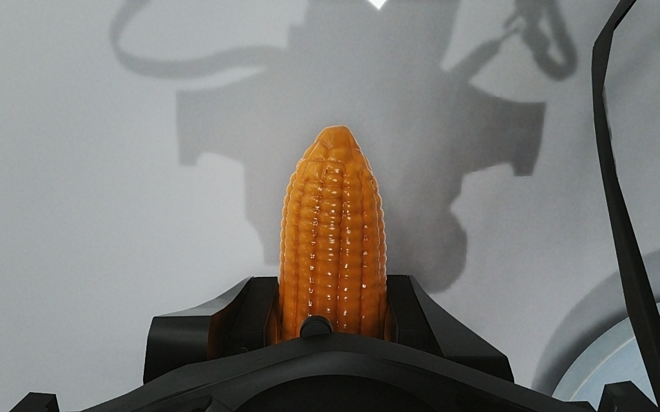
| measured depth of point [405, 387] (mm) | 80 |
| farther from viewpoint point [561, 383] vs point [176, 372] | point [561, 383] |
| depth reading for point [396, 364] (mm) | 78 |
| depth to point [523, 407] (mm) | 81 |
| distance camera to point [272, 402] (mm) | 75 |
